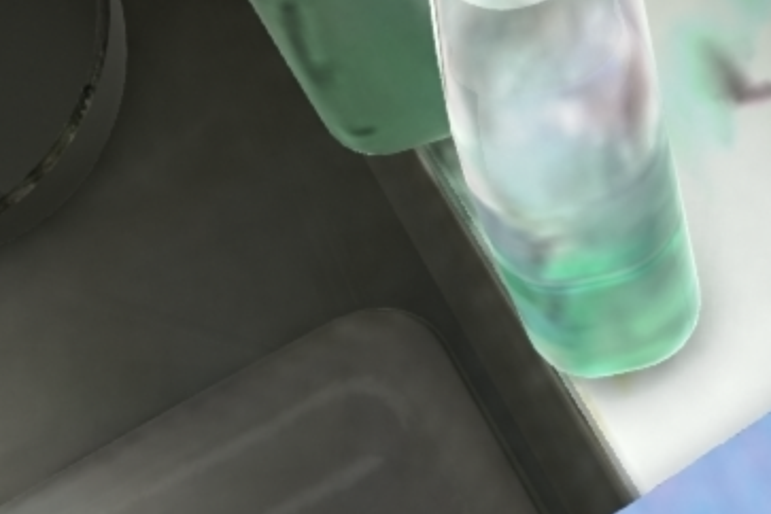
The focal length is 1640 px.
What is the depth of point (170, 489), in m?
0.665
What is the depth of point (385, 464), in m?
0.655
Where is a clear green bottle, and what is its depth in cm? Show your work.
Location: (593, 109)
Edges: (463, 170), (668, 129)
Span in pixels = √((668 - 463)² + (170 - 129)²) = 209 px
Real span ≈ 3.9 cm
Depth = focal length × real span / span in pixels = 1640 × 3.9 / 209 = 30.6 cm
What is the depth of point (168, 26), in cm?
78.5
